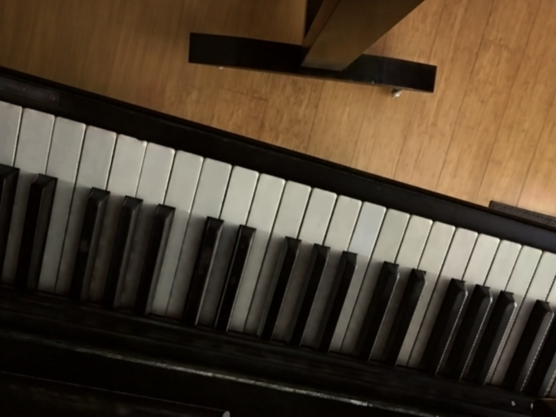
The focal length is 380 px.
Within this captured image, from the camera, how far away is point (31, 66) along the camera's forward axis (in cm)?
100.0

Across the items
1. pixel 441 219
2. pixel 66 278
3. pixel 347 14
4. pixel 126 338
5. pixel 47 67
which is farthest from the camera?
pixel 47 67

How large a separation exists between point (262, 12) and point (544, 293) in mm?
954

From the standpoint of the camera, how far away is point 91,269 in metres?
0.325

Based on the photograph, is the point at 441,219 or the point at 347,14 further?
the point at 347,14

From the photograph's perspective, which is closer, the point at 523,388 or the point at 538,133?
the point at 523,388

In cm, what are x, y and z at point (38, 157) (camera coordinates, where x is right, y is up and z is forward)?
(-19.1, 4.0, 31.0)

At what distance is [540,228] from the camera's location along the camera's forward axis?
375mm

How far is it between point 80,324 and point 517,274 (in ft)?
1.288

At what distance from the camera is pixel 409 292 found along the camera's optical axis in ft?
1.125

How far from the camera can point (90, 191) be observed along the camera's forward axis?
31.8cm

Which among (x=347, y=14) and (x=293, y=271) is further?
(x=347, y=14)

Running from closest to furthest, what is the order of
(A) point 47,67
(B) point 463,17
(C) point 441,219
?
(C) point 441,219 < (A) point 47,67 < (B) point 463,17

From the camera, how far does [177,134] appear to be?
13.18 inches

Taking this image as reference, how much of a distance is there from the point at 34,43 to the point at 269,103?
24.01 inches

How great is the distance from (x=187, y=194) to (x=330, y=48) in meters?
0.551

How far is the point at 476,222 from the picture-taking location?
36.6cm

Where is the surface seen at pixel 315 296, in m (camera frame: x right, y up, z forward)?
(0.034, -0.079, 0.334)

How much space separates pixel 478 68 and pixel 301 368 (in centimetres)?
110.4

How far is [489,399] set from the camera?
346mm

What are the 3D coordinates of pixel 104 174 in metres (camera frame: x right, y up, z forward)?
(-0.142, 0.028, 0.316)

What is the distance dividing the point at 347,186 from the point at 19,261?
0.283 metres

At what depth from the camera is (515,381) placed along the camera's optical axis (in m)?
0.364
